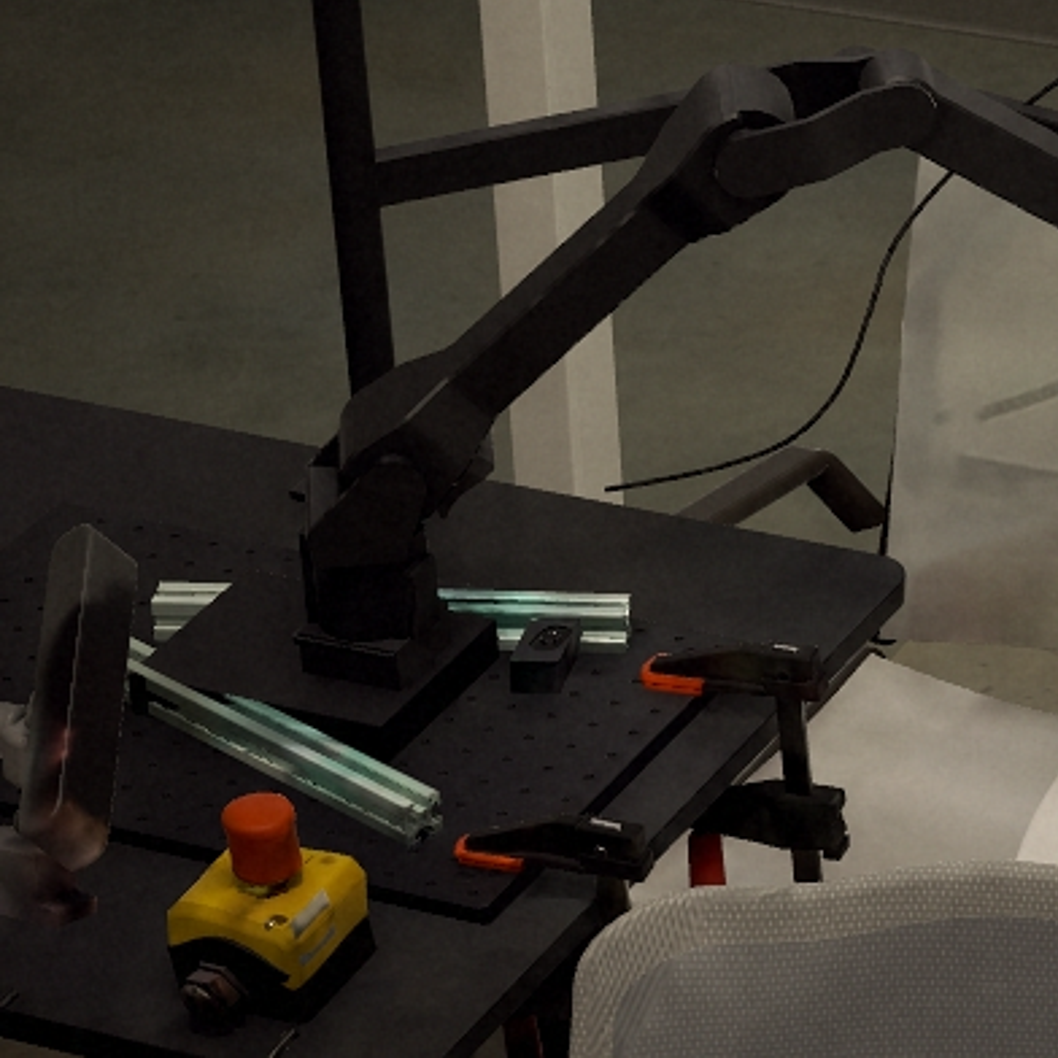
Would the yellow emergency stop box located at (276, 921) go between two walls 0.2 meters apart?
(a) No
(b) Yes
(b)
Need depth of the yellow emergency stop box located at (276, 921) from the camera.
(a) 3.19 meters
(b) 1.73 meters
(a)
